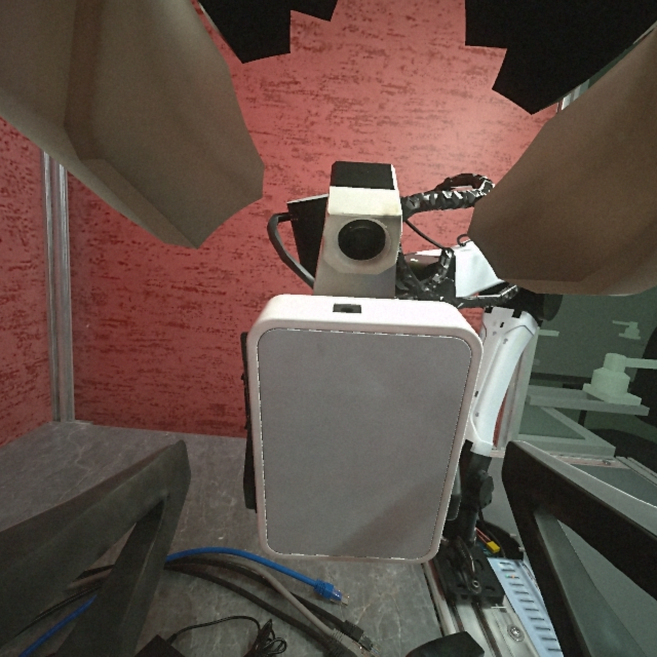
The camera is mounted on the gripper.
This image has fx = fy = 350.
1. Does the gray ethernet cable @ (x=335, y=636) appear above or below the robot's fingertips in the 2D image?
below
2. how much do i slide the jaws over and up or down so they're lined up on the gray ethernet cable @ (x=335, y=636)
0.9 cm left and 33.8 cm down
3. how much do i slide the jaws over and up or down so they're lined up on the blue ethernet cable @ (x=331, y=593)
1.4 cm left and 34.5 cm down
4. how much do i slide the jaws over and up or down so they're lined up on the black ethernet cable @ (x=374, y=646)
3.0 cm right and 34.2 cm down
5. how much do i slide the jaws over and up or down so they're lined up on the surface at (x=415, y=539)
2.6 cm right and 4.8 cm down
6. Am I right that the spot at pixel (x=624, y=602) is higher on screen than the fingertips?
no
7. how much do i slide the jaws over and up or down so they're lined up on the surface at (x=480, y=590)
16.1 cm right and 36.0 cm down
